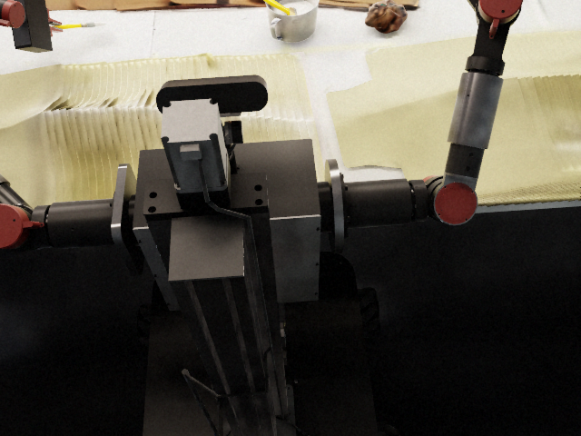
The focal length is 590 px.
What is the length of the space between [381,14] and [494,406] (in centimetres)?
115.0

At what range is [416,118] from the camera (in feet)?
4.437

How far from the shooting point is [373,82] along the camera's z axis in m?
1.454

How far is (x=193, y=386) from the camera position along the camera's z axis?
3.364 feet

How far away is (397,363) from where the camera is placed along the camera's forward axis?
1806mm

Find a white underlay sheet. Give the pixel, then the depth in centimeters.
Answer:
(322, 149), 134.4 centimeters

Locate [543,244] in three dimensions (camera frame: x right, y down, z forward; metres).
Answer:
(0.865, 0.092, 2.025)

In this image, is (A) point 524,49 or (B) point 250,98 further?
(A) point 524,49

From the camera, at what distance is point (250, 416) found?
1069 mm

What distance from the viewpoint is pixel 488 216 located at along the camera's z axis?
2.094 m

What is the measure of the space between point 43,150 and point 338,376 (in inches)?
34.32

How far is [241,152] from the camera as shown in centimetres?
99.2

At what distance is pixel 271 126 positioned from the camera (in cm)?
136.0

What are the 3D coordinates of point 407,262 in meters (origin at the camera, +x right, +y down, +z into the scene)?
(0.394, 0.149, 2.000)

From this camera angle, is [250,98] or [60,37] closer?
[250,98]

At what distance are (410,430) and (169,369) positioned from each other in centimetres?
72.0

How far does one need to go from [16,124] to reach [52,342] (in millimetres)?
819

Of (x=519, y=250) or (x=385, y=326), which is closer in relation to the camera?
(x=385, y=326)
